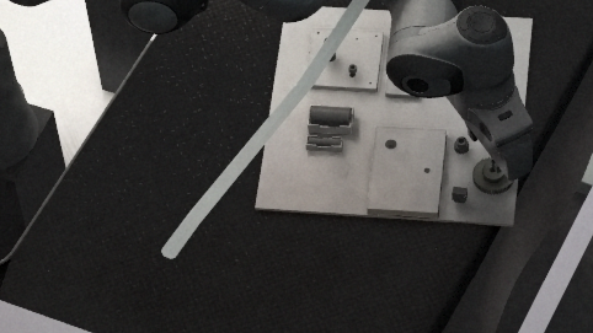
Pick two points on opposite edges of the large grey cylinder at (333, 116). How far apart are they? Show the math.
Actual size ≈ 6.0 cm
Edge pixels: (310, 116), (350, 116)
Apparent size = 350 - 310 = 40 px
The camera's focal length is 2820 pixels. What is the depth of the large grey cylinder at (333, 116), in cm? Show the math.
Distance = focal length · actual size / apparent size = 2820 · 6.0 / 40 = 423.0 cm
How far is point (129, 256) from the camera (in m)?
4.14
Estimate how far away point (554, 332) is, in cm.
497.8
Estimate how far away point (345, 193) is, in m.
4.18
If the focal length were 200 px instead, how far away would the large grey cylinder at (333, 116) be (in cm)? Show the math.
Distance = focal length · actual size / apparent size = 200 · 6.0 / 40 = 30.0 cm
